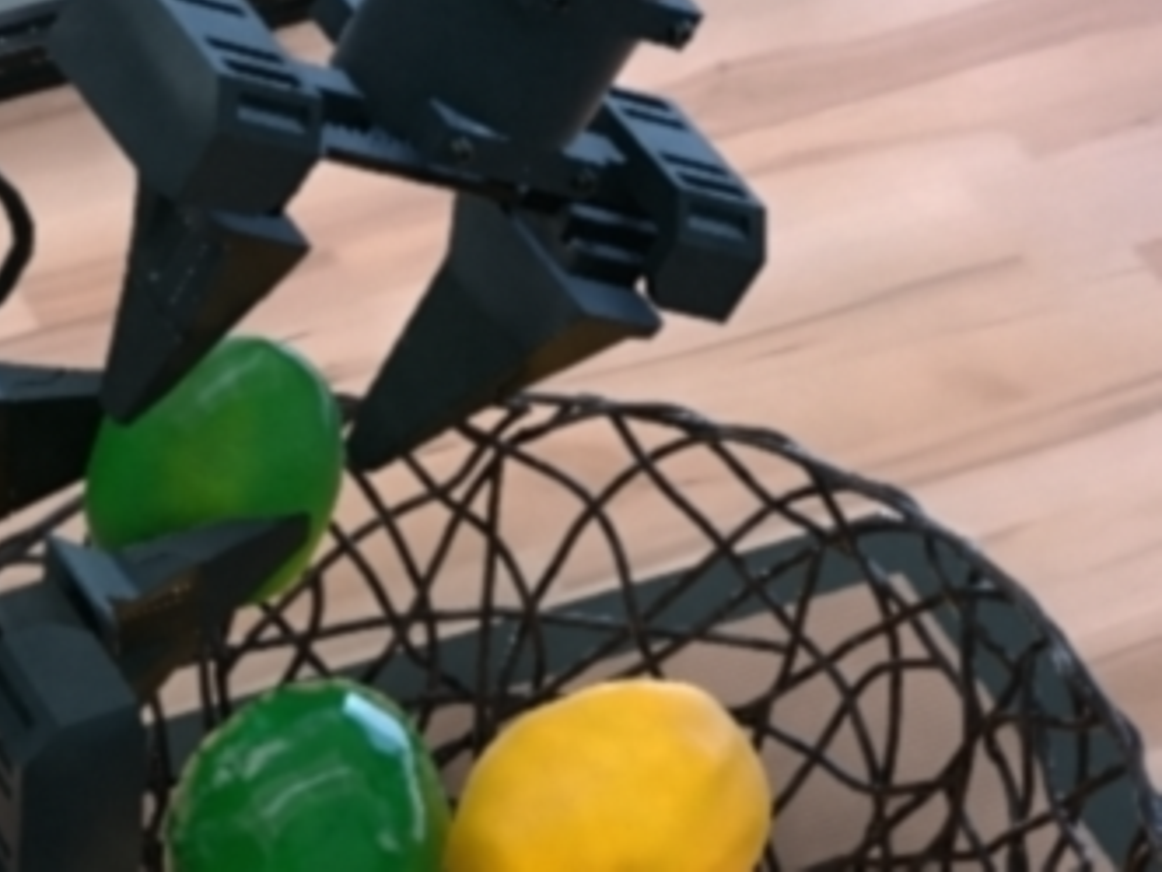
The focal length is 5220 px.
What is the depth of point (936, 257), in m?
1.546
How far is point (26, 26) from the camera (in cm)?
159.1
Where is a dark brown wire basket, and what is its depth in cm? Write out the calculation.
Position in the image: (222, 656)
Edges: (334, 546), (1137, 727)
Size in pixels = √((1137 - 334)² + (727 - 546)²) = 823 px
True size ≈ 21.6 cm
Distance = focal length · true size / size in pixels = 5220 · 21.6 / 823 = 137.0 cm
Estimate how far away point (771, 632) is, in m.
1.424
